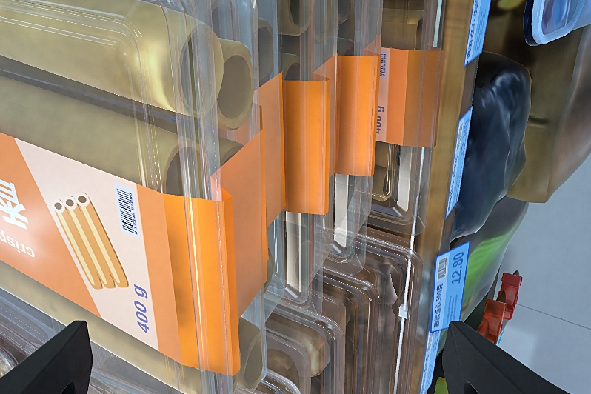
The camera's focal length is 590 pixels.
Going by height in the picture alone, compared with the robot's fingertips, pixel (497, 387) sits lower.
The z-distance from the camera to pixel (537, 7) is 46.0 centimetres.
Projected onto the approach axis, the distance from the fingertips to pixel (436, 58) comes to 23.7 centimetres.
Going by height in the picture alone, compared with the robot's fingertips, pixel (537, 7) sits higher.
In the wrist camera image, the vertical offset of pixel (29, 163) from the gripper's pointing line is 0.6 centimetres up.
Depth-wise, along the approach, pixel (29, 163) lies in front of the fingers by 8.6 centimetres.
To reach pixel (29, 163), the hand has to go left.
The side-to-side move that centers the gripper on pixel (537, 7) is 21.7 centimetres right.
